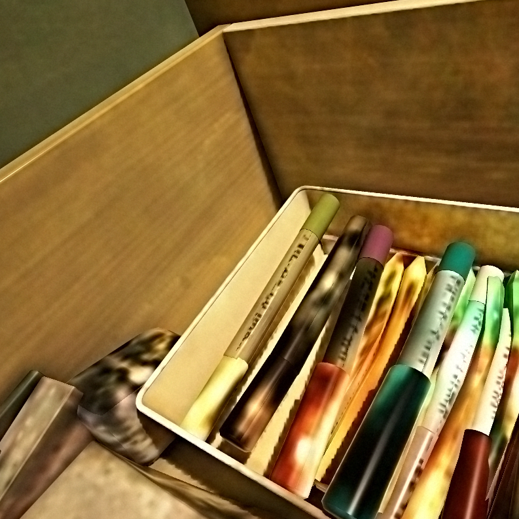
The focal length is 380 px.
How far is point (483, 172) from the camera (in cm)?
21.0
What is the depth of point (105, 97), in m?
0.231
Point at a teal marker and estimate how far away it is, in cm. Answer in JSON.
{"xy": [350, 505], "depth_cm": 11.2}
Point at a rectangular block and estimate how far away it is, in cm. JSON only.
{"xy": [30, 451], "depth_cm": 15.0}
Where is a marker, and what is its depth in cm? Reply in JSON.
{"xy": [307, 449], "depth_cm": 14.1}
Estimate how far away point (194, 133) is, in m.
0.224
